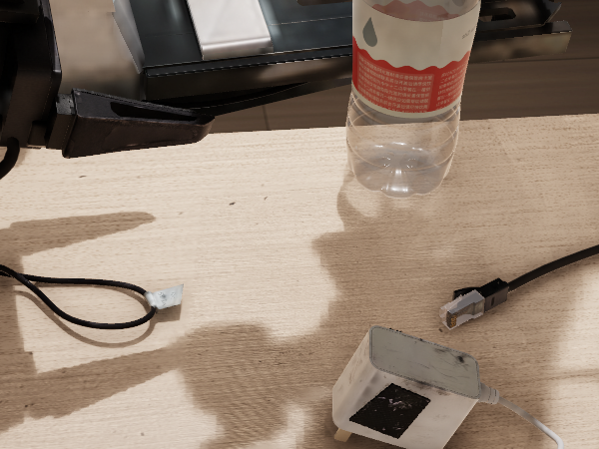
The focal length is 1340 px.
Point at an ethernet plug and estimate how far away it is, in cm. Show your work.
Pixel: (459, 313)
Edges: (440, 316), (507, 283)
Span in pixels = sqrt((507 - 440)^2 + (316 - 283)^2) = 75 px
Physical span: about 4.1 cm
Depth = focal length * physical span / span in pixels = 1340 * 4.1 / 75 = 73.3 cm
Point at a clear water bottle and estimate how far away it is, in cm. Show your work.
Pixel: (420, 63)
Edges: (352, 28), (473, 41)
Span in pixels = sqrt((473 - 352)^2 + (41 - 28)^2) = 122 px
Physical span: about 6.4 cm
Depth = focal length * physical span / span in pixels = 1340 * 6.4 / 122 = 70.3 cm
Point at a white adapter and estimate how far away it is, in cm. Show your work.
Pixel: (421, 381)
Edges: (340, 376), (465, 417)
Span in pixels = sqrt((465 - 340)^2 + (417 - 376)^2) = 132 px
Physical span: about 5.9 cm
Depth = focal length * physical span / span in pixels = 1340 * 5.9 / 132 = 59.9 cm
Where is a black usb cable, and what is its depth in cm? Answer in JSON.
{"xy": [159, 298], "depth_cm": 67.6}
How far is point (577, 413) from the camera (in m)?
0.643
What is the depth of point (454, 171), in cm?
78.4
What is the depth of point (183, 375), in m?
0.647
